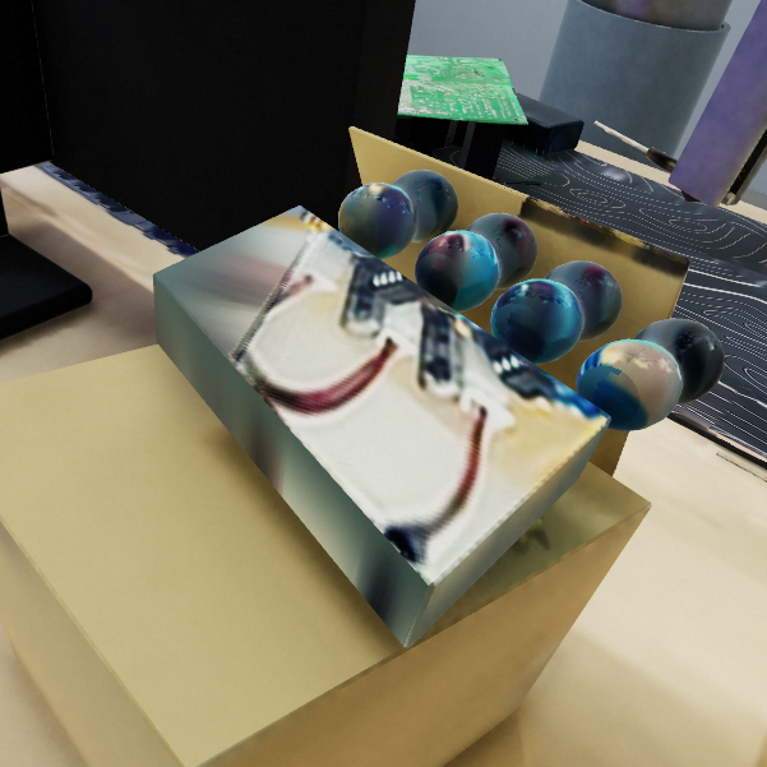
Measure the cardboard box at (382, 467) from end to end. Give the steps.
Physical size ≈ 17.9 cm
Opposite edges: (37, 689), (687, 272)
Size in the image = √((687 − 37)² + (689 − 272)²) = 772 px
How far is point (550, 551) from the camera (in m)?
0.146
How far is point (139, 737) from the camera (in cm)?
11.7
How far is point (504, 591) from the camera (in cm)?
13.7
